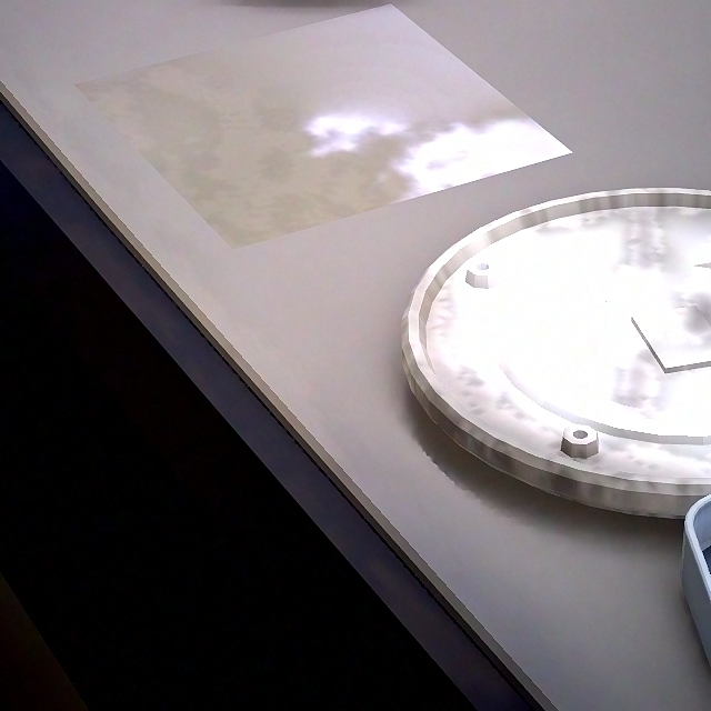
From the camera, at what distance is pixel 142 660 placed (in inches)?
66.79

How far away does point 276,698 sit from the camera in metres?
1.666

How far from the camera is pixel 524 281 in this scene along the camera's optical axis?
0.614 metres

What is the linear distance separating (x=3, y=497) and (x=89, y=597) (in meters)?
0.121

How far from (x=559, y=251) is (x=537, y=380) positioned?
53 millimetres

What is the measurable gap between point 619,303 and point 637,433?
0.049m

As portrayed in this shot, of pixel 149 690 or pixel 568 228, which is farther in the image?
pixel 149 690

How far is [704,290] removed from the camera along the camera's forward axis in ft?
2.012

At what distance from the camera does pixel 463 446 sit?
571 mm

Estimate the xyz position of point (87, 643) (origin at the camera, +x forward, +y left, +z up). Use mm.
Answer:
(1710, 160, -172)

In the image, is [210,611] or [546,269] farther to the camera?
[210,611]

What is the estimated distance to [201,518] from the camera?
1.812 m

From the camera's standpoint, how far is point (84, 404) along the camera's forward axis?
1919mm

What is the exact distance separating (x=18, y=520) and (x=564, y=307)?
1.237 metres

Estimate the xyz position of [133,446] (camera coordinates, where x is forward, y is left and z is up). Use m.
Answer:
(1.879, 0.145, -0.059)

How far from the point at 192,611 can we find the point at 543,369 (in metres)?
1.166

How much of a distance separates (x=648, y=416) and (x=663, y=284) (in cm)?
5.2

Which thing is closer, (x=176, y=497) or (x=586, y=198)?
(x=586, y=198)

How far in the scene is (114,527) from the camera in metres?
1.806

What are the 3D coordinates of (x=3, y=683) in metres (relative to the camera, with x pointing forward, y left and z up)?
(0.893, 0.109, -0.102)

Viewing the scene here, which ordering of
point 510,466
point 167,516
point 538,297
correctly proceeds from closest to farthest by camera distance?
point 510,466 → point 538,297 → point 167,516

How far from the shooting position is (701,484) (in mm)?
550

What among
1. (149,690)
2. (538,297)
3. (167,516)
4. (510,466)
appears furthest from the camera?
(167,516)
